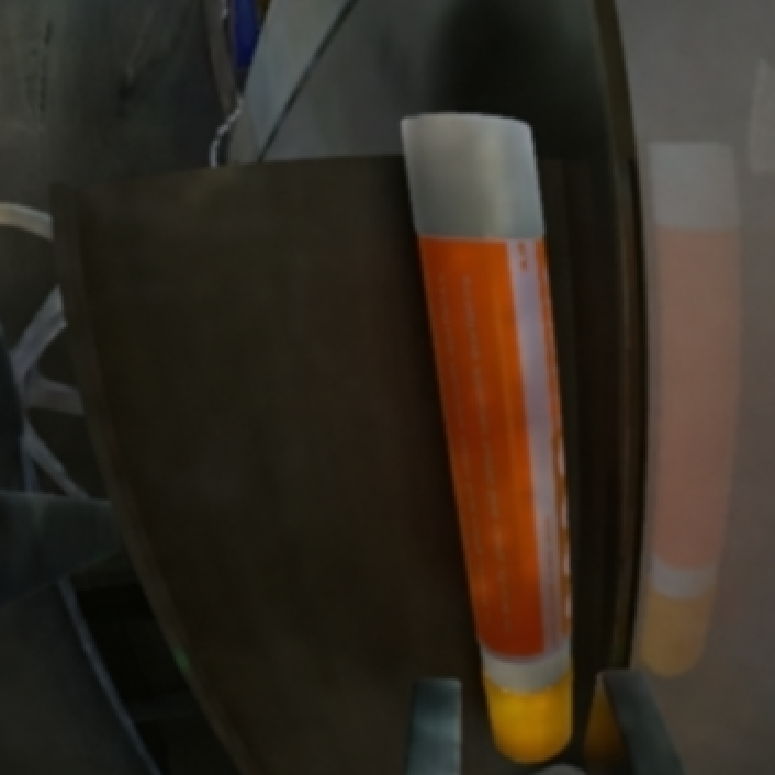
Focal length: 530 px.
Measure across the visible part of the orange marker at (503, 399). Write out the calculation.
Real size: about 1.6 cm
Edges: (443, 408), (557, 392)
Apparent size = sqrt((557 - 443)^2 + (408 - 392)^2) = 115 px
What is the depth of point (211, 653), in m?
0.070
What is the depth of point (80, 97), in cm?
66.2
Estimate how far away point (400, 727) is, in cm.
9.1
